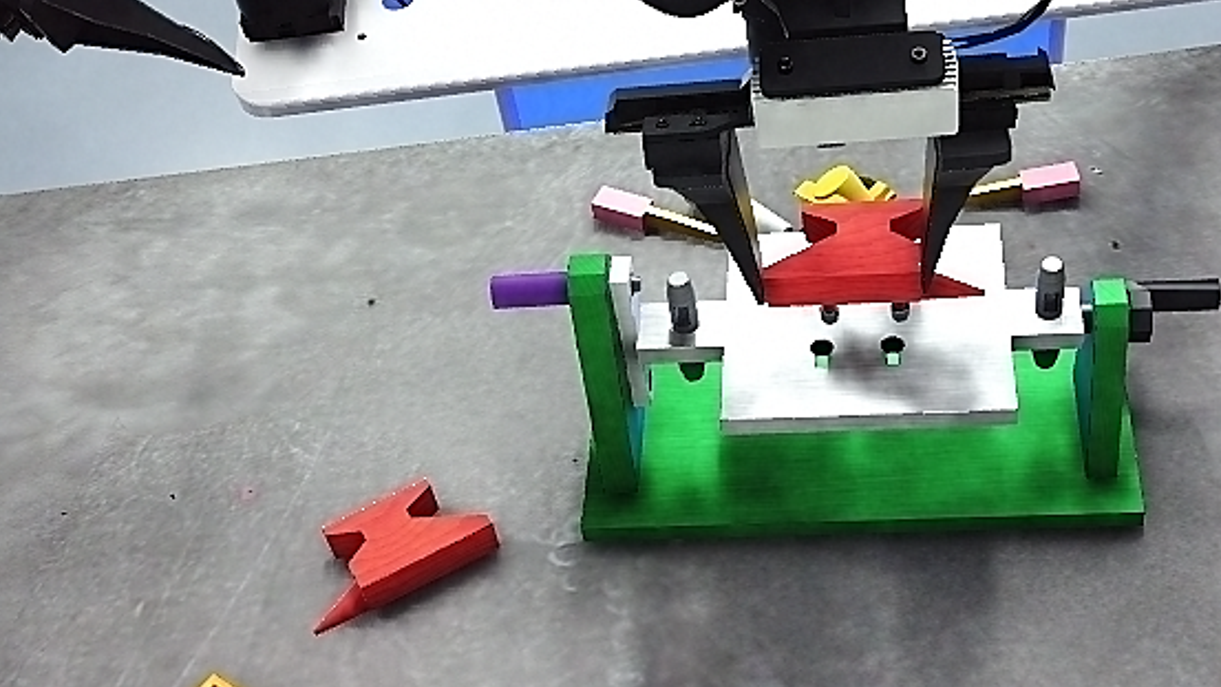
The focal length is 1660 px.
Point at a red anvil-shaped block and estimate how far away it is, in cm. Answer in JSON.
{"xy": [879, 241], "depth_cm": 68.1}
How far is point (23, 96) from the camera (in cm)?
225.5
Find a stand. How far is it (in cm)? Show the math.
Pixel: (802, 407)
Opposite edges: (585, 389), (1125, 373)
Span in pixels = √((1125 - 585)² + (389 - 373)²) = 540 px
Real span ≈ 23.3 cm
Depth = focal length × real span / span in pixels = 1660 × 23.3 / 540 = 71.6 cm
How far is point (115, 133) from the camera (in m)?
2.188
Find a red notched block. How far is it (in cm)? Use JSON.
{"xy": [387, 531], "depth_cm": 74.7}
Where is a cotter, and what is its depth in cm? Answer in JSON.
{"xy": [1023, 188], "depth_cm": 87.0}
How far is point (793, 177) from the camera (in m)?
0.904
